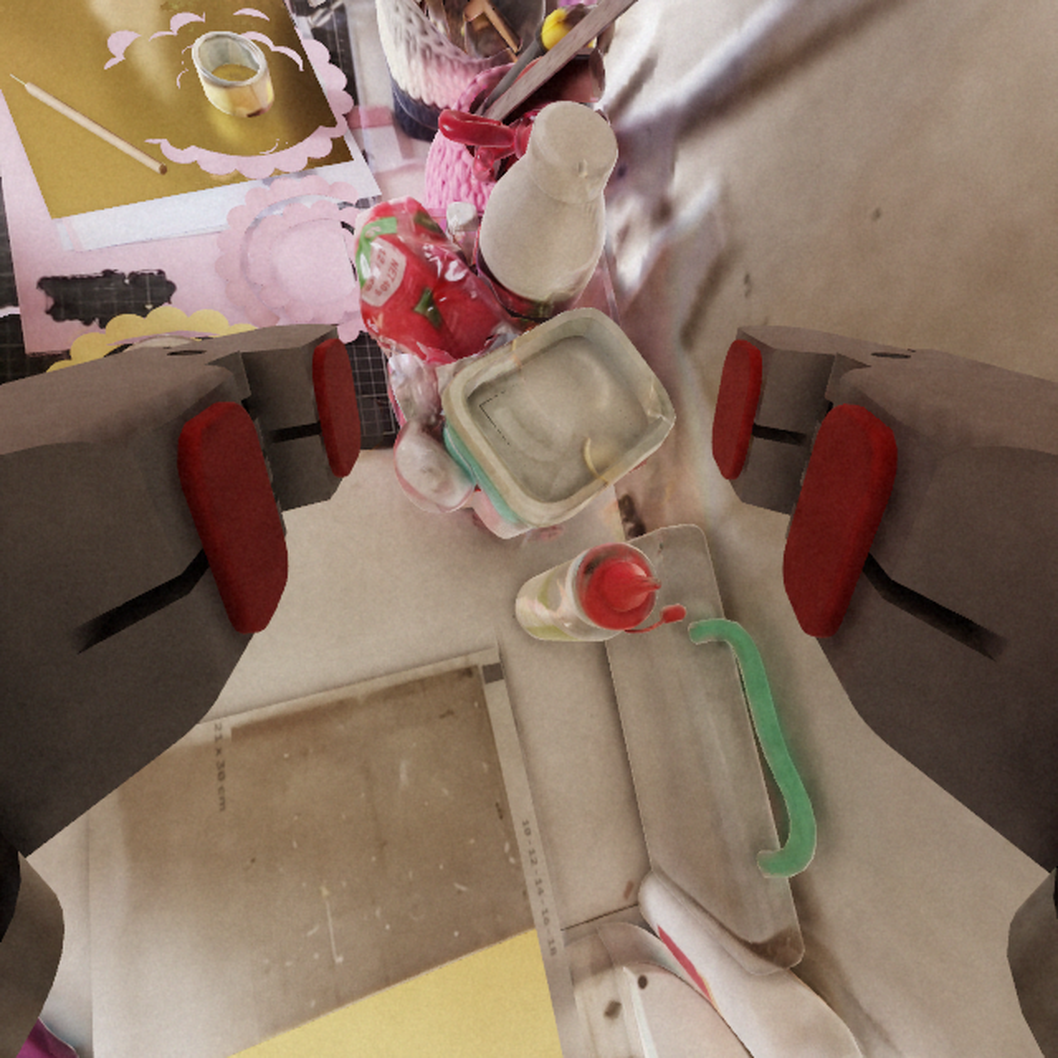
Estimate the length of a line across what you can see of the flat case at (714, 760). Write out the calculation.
Actual size ~ 23.1 cm
Edges: (666, 527), (760, 975)
Apparent size = sqrt((760 - 666)**2 + (975 - 527)**2) = 458 px
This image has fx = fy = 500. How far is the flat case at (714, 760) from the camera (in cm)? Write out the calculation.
Distance from the camera = focal length * actual size / apparent size = 500 * 23.1 / 458 = 25.2 cm
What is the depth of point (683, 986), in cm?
29.7
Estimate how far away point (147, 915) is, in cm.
27.1
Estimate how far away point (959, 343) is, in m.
0.157
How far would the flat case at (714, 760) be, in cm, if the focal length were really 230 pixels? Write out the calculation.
Distance from the camera = focal length * actual size / apparent size = 230 * 23.1 / 458 = 11.6 cm
